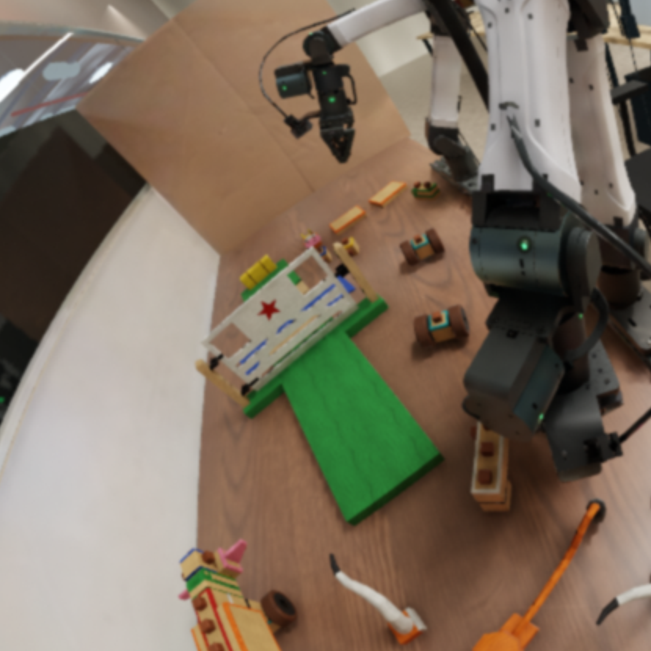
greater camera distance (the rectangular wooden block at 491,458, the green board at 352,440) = The green board
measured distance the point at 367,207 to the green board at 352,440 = 28 inches
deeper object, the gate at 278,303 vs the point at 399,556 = The gate at 278,303
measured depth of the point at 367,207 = 43 inches
